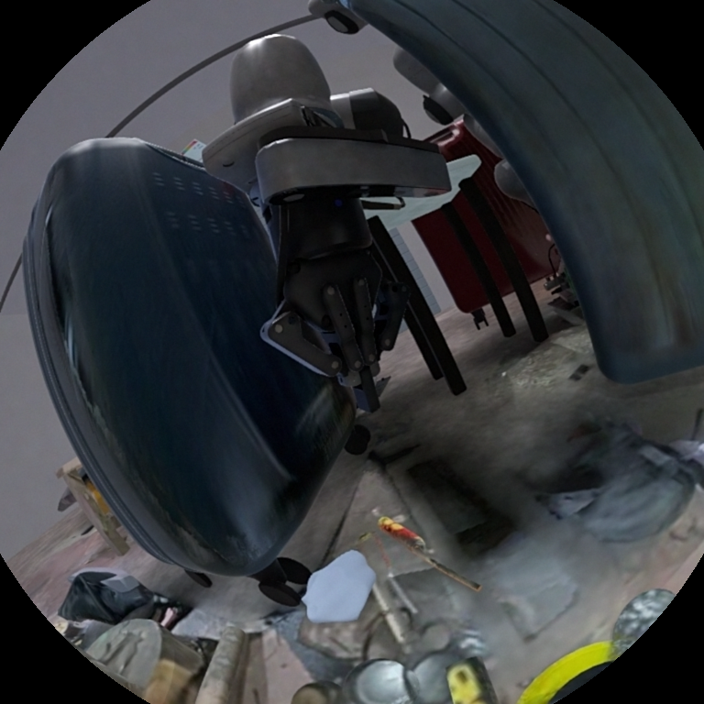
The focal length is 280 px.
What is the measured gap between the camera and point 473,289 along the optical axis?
85.9cm

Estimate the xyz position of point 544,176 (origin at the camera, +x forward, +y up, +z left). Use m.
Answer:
(0.199, 0.181, -0.198)

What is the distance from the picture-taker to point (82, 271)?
0.154 meters

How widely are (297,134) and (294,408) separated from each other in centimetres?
27.2

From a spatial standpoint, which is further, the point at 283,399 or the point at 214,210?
the point at 214,210

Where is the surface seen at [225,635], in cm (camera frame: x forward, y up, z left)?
(15.8, -29.1, 12.9)

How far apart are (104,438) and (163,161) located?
1.113 ft

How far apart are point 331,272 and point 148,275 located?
0.561 feet

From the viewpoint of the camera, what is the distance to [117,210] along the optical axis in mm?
183

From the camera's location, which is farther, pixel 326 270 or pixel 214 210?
pixel 214 210

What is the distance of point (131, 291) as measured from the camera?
0.603 feet

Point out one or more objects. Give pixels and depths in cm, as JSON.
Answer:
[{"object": "white cloth rag", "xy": [331, 602], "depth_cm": 18.0}, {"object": "dark blue suitcase", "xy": [197, 494], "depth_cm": 18.0}, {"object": "low wooden bench", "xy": [111, 522], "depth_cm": 46.0}, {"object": "low seat", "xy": [390, 260], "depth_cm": 51.2}]

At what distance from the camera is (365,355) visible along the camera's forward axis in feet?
0.690

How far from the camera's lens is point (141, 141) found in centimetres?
22.1

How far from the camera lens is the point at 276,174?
0.097m

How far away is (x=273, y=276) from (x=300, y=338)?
0.847 ft

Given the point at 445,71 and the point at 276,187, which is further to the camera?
the point at 445,71

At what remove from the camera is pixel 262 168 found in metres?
0.098
